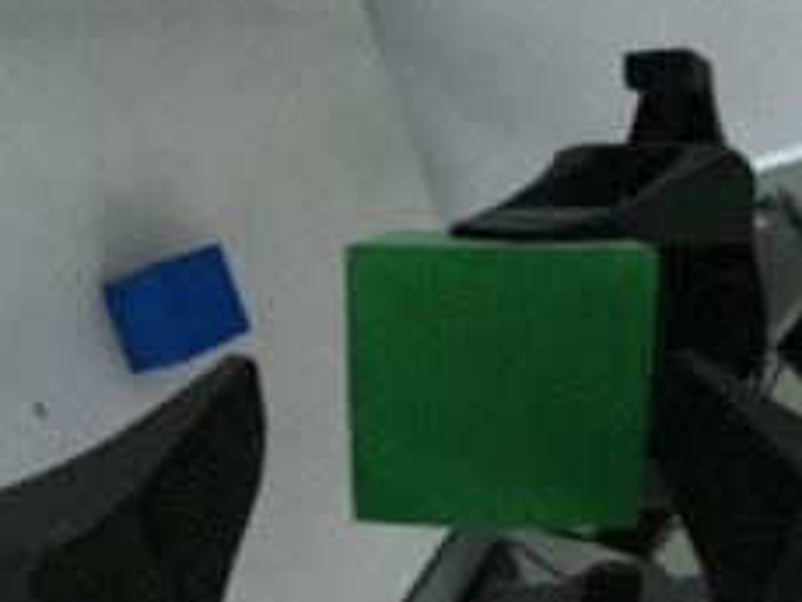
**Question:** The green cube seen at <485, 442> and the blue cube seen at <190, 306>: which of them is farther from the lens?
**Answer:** blue cube

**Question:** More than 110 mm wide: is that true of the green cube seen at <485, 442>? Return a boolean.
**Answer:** False

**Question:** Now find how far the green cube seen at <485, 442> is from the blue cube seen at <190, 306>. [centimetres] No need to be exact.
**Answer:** 22

